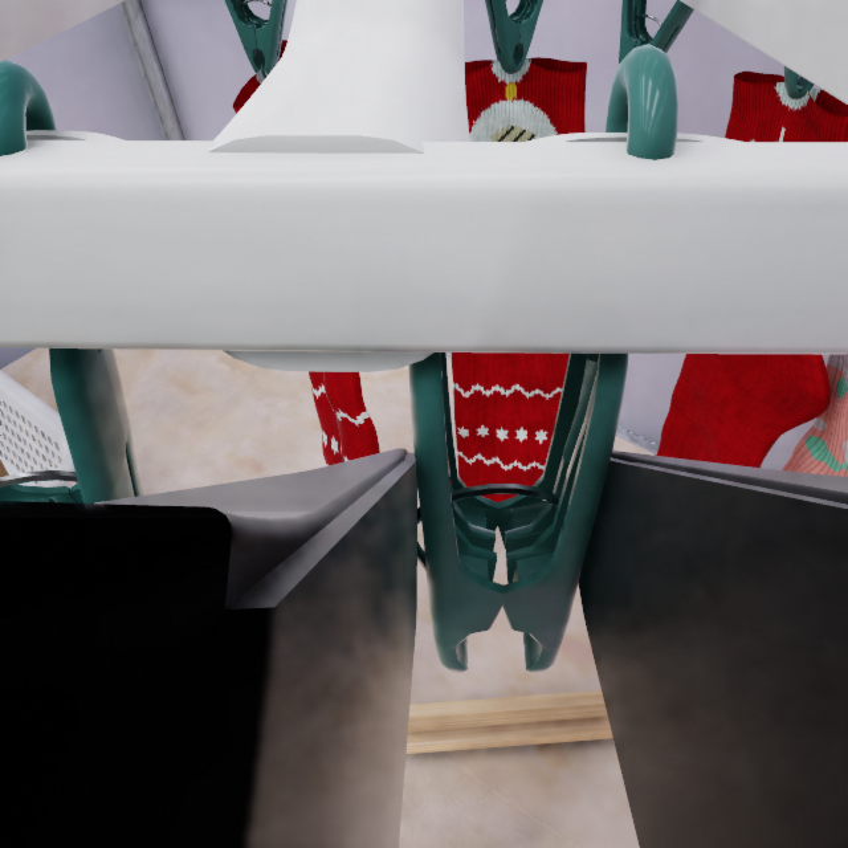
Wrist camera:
### Should you shift left or right to be lined up with the wooden rack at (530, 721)? Use a full sentence.
Horizontally, the wooden rack is offset from the gripper to the right.

### tool tip to the spot at (526, 25), distance please
No need to be exact. Use a full sentence.
The distance from the fingertips to the spot at (526, 25) is 0.32 m.

### Which do the jaws come closer to, the spot at (460, 56) or the spot at (546, 435)? Use a full sentence.
If you compare the spot at (460, 56) and the spot at (546, 435), the one nearest the gripper jaws is the spot at (460, 56).

### From the fingertips, how far forward (along the gripper axis) is the wooden rack? No need to be exact. Use a full sentence.
The remaining forward travel before the fingers are even with the wooden rack is 0.18 m.

